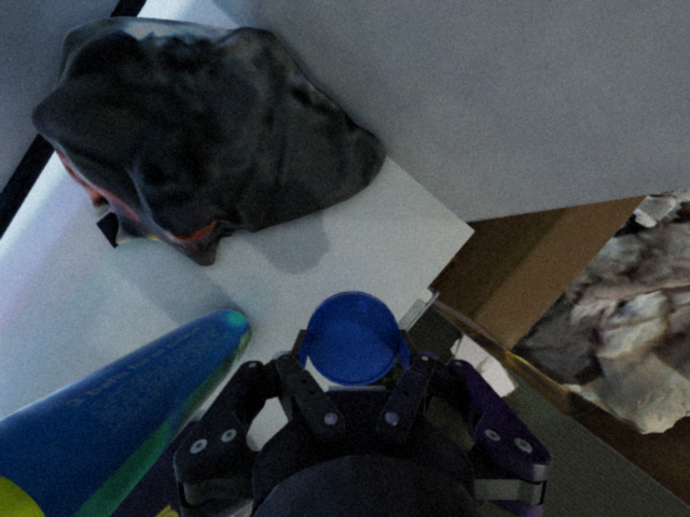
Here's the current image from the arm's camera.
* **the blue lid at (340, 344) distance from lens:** 174 millimeters
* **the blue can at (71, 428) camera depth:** 102 millimeters
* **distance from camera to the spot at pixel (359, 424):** 92 millimeters
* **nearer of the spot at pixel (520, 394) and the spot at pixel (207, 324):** the spot at pixel (207, 324)
